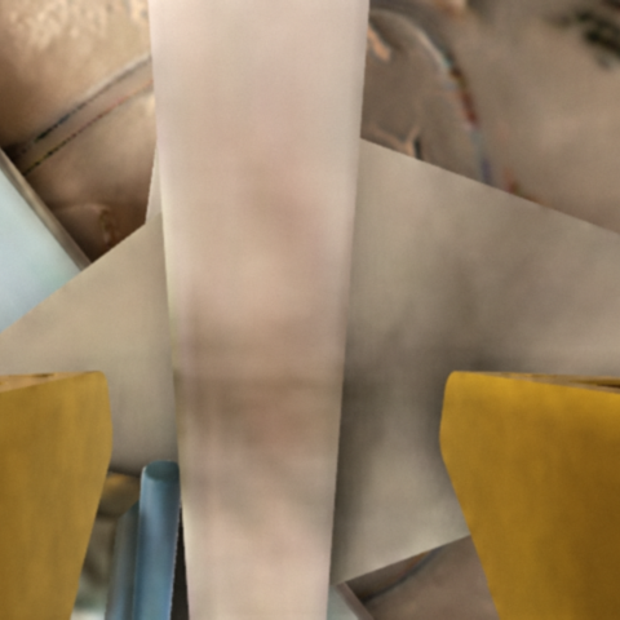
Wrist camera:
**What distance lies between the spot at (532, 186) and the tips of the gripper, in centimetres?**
Approximately 12.9 cm.

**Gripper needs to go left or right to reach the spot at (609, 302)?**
Should be right.

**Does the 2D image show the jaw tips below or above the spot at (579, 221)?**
The jaw tips appear below the spot at (579, 221) in the 2D image.

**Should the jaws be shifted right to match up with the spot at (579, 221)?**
yes

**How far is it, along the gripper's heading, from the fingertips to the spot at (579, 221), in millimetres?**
Something like 16 mm.

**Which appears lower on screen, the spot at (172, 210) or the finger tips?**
The finger tips are lower in the 2D image.

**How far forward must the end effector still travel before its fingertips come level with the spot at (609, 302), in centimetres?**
1.1 cm forward.

